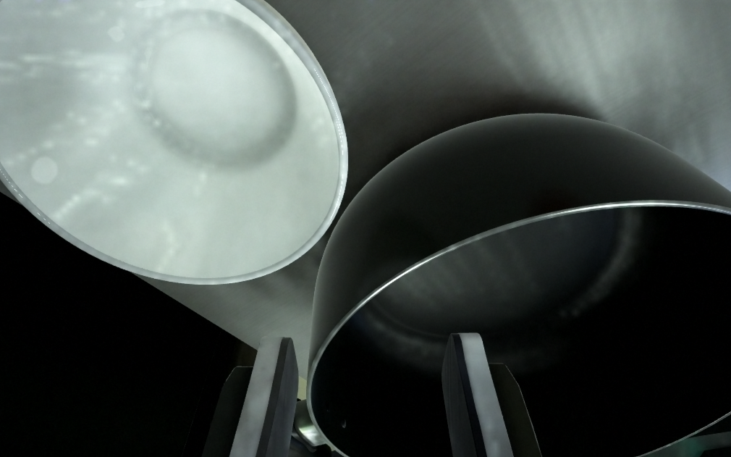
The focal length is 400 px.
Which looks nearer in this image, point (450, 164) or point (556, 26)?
point (450, 164)

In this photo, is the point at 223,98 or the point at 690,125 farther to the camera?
the point at 690,125

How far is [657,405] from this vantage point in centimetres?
26.3

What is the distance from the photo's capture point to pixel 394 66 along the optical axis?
0.666 feet

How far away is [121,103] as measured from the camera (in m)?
0.19

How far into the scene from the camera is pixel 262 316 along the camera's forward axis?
0.32m

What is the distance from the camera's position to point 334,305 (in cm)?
17.3

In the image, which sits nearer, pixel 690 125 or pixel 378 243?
pixel 378 243

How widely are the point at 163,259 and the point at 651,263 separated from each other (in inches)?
12.13

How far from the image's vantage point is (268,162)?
8.61 inches

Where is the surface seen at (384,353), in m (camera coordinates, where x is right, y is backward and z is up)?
(0.016, -0.324, -0.102)

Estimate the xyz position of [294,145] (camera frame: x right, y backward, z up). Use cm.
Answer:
(-3.7, -20.7, 4.4)

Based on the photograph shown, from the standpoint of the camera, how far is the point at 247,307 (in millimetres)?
310

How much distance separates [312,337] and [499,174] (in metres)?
0.12

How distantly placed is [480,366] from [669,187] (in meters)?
0.11

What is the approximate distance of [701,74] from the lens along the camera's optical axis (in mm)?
213

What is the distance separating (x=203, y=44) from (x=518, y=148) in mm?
151

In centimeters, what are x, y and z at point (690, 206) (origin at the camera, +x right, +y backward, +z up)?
(10.8, -13.2, 0.7)

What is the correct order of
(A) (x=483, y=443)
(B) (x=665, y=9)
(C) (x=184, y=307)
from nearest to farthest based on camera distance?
(A) (x=483, y=443) < (B) (x=665, y=9) < (C) (x=184, y=307)

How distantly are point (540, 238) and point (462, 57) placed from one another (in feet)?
0.46

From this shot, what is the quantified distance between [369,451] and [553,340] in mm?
179

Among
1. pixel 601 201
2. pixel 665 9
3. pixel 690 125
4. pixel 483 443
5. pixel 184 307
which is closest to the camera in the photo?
pixel 483 443

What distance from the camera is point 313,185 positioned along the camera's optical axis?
0.612 feet
